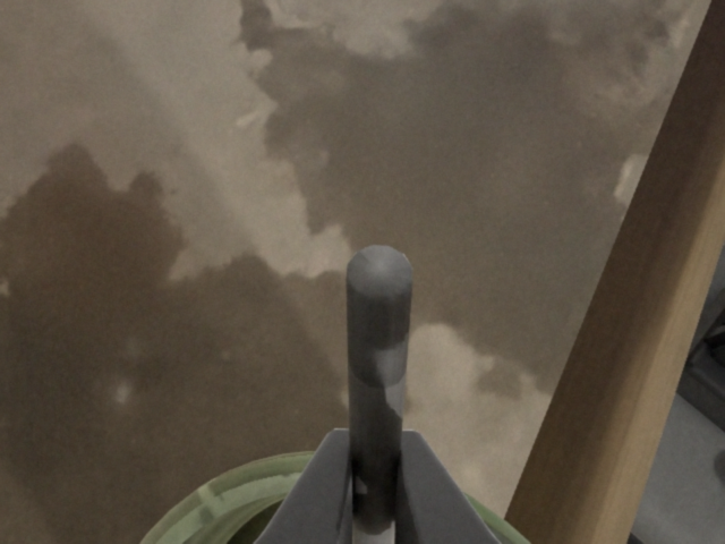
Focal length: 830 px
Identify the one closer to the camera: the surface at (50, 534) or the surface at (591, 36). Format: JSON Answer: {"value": "surface at (50, 534)"}
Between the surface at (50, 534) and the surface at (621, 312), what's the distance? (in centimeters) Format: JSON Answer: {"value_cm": 33.3}
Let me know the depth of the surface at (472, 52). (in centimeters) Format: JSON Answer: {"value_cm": 48.8}
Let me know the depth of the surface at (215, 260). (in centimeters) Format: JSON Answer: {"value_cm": 44.4}
